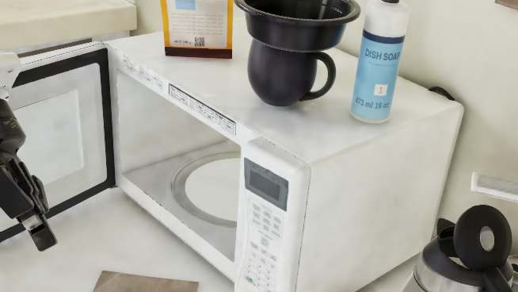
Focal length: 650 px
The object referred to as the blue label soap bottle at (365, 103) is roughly 17.5 cm long.
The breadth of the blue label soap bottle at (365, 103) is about 6.0 cm.
